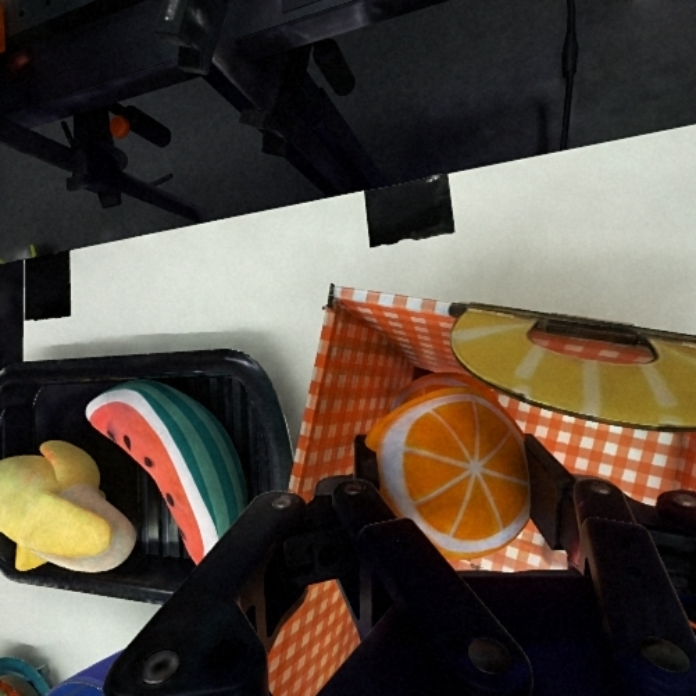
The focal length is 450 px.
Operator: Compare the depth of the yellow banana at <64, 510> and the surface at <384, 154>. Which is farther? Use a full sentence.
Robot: Of the yellow banana at <64, 510> and the surface at <384, 154>, the one farther from the camera is the surface at <384, 154>.
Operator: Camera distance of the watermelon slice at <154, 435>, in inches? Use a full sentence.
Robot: From the viewpoint of this photo, the watermelon slice at <154, 435> is 10.0 inches away.
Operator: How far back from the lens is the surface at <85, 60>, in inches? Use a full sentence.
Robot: Along the camera's viewing axis, the surface at <85, 60> is 12.0 inches out.
